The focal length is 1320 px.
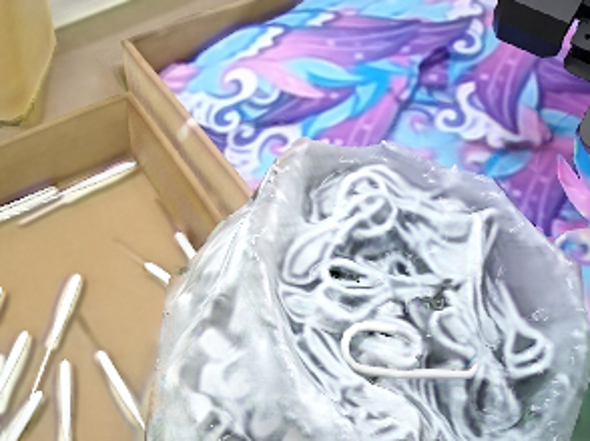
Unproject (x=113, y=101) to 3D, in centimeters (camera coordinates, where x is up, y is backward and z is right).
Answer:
(7.2, -79.0, -11.0)

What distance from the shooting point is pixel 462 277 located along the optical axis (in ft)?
1.908

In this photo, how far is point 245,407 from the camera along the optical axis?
1.734 ft

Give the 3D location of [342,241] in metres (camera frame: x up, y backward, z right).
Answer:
(-0.009, -0.566, 0.020)

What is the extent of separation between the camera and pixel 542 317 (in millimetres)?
584

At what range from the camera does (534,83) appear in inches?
33.52

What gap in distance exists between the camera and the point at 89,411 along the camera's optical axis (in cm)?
71.2

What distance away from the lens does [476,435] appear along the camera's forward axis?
0.562m

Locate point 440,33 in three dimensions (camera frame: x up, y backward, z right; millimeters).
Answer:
(121, -865, 94)

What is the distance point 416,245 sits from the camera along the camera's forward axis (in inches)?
23.51

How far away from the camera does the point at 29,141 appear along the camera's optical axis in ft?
2.534

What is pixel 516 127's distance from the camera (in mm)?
821
